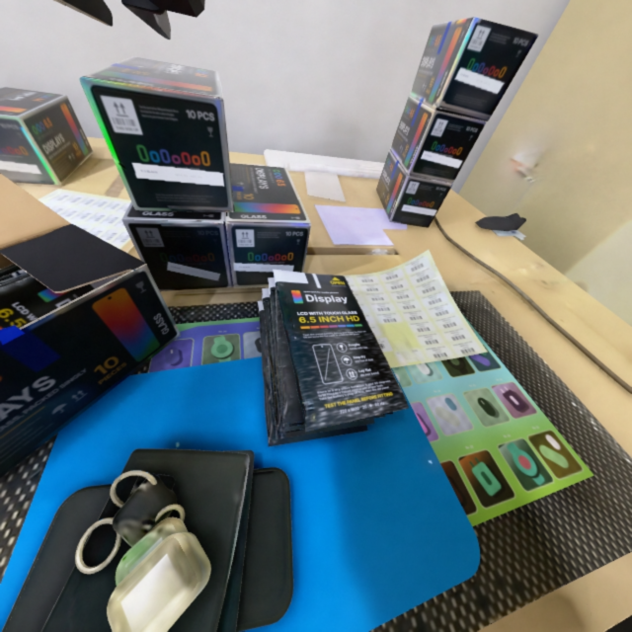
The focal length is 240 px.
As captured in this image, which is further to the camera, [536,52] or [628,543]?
[536,52]

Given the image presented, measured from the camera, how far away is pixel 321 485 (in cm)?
20.0

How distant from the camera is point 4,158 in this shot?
399 mm

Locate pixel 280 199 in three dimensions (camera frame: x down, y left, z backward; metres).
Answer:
(-0.156, 0.047, -0.320)

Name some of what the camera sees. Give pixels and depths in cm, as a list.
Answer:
- black packaging (328, 320): 24.6 cm
- off-white flat strip (323, 185): 62.9 cm
- open cardboard box (70, 371): 18.3 cm
- green printed sheet (479, 404): 27.5 cm

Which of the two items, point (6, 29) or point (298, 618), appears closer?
point (298, 618)

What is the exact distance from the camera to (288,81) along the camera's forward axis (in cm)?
69.0

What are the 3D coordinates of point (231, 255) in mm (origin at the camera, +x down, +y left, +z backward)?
(-76, 105, -296)

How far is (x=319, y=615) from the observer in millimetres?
154

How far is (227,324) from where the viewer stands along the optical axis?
0.29 metres

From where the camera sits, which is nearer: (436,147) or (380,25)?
(436,147)

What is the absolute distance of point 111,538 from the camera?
143mm

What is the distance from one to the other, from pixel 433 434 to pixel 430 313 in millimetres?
177

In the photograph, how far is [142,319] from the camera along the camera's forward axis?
219 mm

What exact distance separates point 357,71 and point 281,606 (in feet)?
3.52

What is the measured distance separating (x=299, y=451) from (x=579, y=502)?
10.54 inches

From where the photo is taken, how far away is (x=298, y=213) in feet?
0.99

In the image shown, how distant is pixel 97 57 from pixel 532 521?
1155mm
